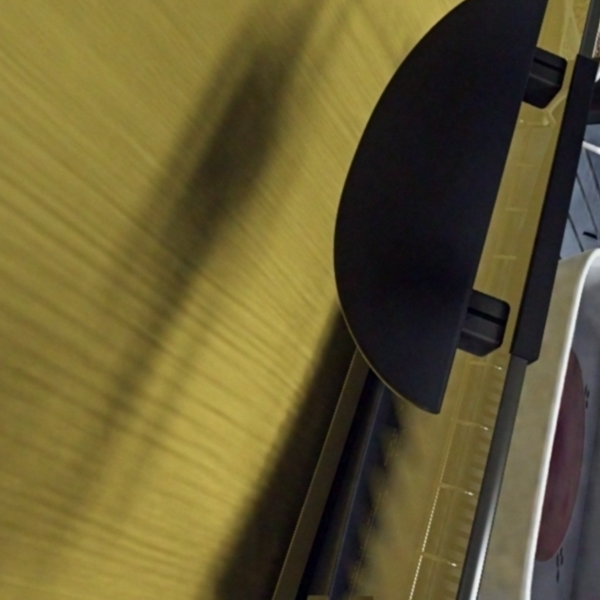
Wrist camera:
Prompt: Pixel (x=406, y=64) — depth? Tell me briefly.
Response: 170 millimeters from the camera.

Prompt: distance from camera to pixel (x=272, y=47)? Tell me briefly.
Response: Looks like 258 millimeters.

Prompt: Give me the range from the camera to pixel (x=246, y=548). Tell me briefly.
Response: Looks like 275 millimeters.

